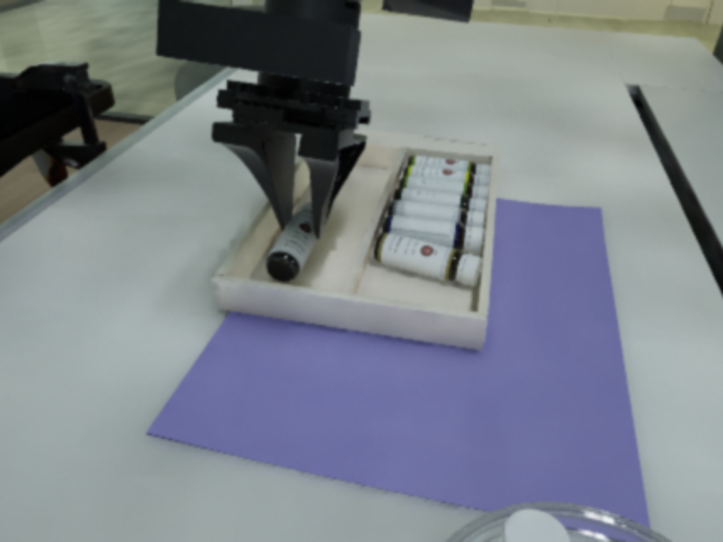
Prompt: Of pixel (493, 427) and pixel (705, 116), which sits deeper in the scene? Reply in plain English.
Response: It would be pixel (705, 116).

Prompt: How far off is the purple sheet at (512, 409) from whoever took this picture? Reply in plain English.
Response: 33.7 centimeters from the camera.

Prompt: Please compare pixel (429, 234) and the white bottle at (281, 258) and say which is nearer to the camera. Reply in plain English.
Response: The closer one is the white bottle at (281, 258).

